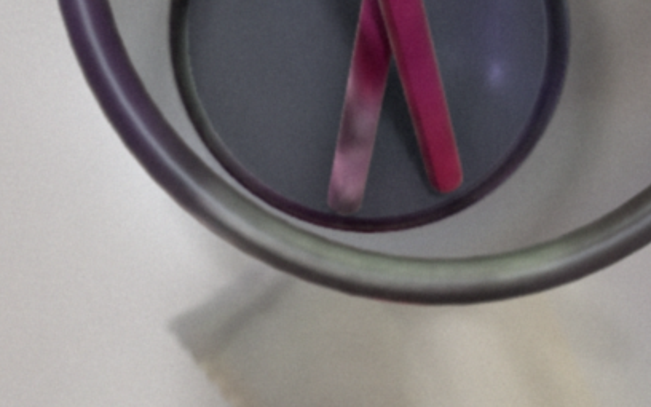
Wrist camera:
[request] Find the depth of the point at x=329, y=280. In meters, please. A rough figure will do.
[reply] 0.12 metres
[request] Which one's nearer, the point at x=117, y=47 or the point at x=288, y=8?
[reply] The point at x=117, y=47
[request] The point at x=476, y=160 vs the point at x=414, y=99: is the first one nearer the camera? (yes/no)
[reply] No
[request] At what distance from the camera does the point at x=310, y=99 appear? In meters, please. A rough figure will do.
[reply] 0.22 metres
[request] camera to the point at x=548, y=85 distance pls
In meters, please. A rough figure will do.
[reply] 0.22 metres
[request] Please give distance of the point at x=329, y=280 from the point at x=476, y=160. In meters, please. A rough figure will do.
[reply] 0.11 metres
